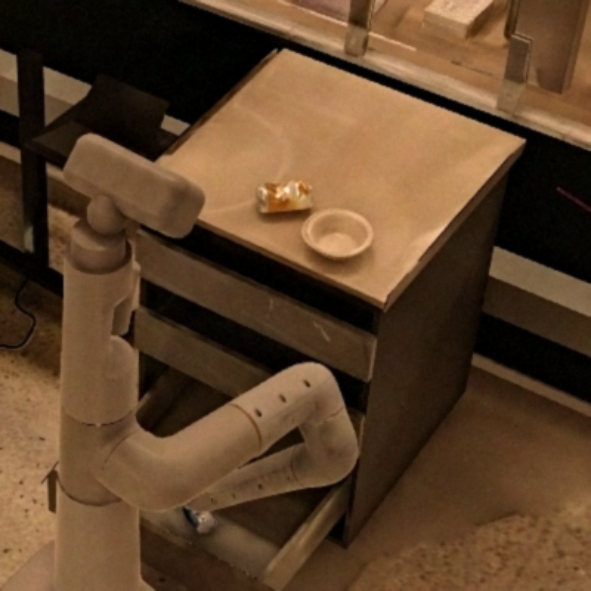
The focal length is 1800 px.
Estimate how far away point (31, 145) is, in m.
4.018
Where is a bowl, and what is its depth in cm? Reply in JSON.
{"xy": [339, 240], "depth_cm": 366.7}
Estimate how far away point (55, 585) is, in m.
3.672
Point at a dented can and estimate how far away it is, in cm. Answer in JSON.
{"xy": [290, 194], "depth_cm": 368.8}
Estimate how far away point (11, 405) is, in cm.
450.7
